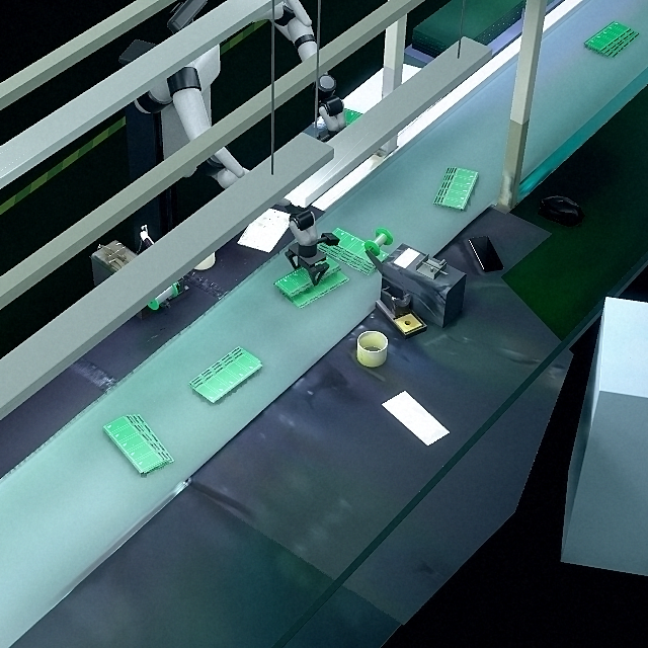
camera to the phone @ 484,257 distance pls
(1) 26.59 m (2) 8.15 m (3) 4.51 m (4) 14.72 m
3
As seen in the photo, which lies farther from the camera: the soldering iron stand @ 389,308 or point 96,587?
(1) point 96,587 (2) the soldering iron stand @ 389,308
2
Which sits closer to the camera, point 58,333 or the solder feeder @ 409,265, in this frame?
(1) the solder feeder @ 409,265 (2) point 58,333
2
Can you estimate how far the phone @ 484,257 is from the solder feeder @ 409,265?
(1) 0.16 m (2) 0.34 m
2
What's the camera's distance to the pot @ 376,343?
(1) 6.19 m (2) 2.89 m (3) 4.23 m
3
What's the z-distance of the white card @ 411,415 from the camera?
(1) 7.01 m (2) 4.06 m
2
